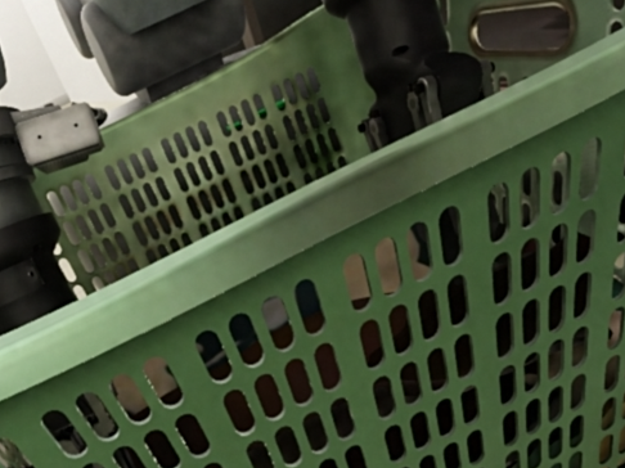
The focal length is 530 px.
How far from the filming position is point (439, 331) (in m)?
0.255

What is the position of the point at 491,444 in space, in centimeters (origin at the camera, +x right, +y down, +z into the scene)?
(9.0, 11.4, 30.9)

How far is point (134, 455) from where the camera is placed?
1.235 ft

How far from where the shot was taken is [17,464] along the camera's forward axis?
386mm

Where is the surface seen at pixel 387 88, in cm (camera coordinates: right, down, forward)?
(3.9, -8.7, 34.9)

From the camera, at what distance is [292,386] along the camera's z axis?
0.396 m

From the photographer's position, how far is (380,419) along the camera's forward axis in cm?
26.0

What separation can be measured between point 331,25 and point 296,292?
0.279 metres

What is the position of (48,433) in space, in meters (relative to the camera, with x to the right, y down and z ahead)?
(-0.099, 0.076, 0.176)

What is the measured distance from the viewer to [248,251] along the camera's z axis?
0.176 m

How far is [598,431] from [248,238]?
0.919 feet

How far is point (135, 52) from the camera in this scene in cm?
70.6

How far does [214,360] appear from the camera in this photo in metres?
0.509

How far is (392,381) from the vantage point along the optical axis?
0.253m
